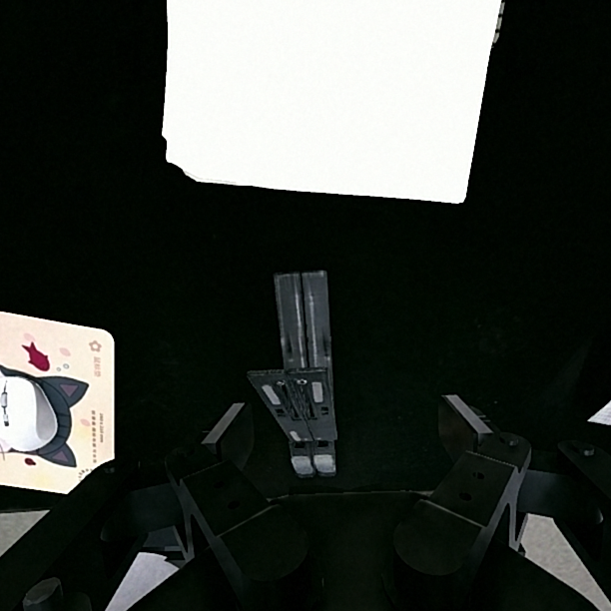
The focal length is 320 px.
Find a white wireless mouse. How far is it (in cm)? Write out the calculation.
Position in the image: (22, 413)
Edge pixels: (1, 377), (37, 449)
Apparent size = sqrt((37 - 1)^2 + (449 - 377)^2) = 80 px
Physical size ≈ 9.9 cm
Depth = focal length * physical size / apparent size = 320 * 9.9 / 80 = 39.6 cm
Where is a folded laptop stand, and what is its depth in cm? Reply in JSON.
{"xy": [315, 382], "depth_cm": 24.9}
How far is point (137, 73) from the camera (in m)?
0.303
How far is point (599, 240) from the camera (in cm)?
35.7
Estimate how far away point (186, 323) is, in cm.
37.8
